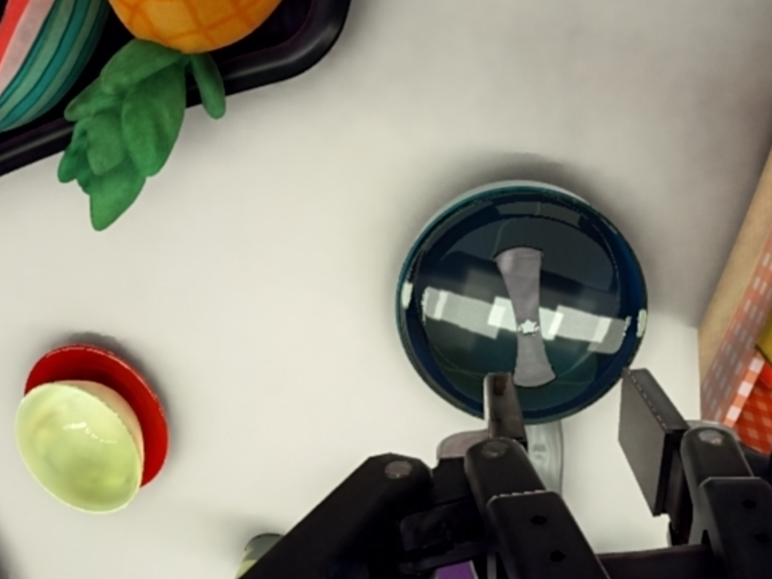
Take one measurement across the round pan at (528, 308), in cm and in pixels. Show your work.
Real size ≈ 11.1 cm
Edge pixels: (400, 308), (647, 308)
Size in the image = 647 - 400 = 247 px
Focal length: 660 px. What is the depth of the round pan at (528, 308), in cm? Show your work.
Distance from the camera = focal length * real size / size in the image = 660 * 11.1 / 247 = 29.7 cm
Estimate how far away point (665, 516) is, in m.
0.376
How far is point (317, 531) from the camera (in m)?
0.103
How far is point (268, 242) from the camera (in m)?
0.310
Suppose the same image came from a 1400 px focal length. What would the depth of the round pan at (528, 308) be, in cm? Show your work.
Distance from the camera = focal length * real size / size in the image = 1400 * 11.1 / 247 = 62.9 cm
